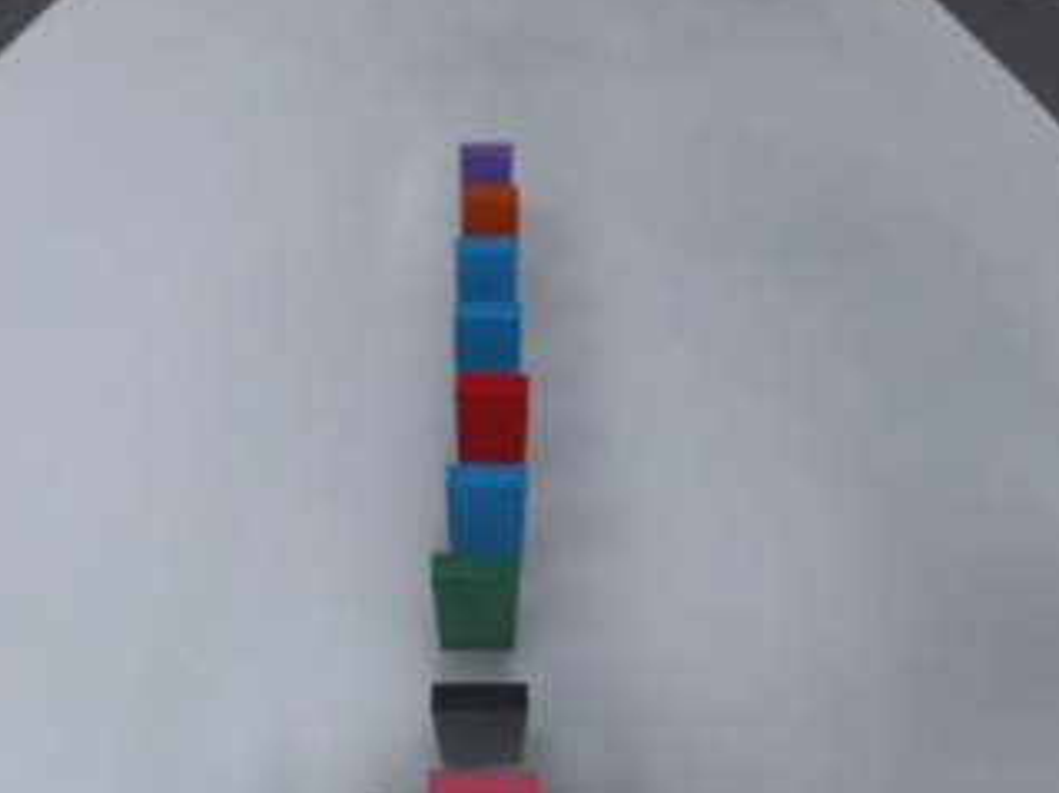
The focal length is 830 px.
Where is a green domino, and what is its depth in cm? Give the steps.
Location: (486, 618)
Edges: (435, 600), (517, 600)
Size in pixels = 517 - 435 = 82 px
Physical size ≈ 2.0 cm
Distance from the camera = focal length × physical size / size in pixels = 830 × 2.0 / 82 = 20.2 cm
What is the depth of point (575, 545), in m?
0.24
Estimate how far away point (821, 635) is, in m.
0.21
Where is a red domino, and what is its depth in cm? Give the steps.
Location: (476, 399)
Edges: (455, 418), (527, 418)
Size in pixels = 527 - 455 = 72 px
Physical size ≈ 2.0 cm
Distance from the camera = focal length × physical size / size in pixels = 830 × 2.0 / 72 = 23.1 cm
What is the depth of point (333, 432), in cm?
27.0
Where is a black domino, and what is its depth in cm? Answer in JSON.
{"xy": [492, 724], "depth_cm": 16.3}
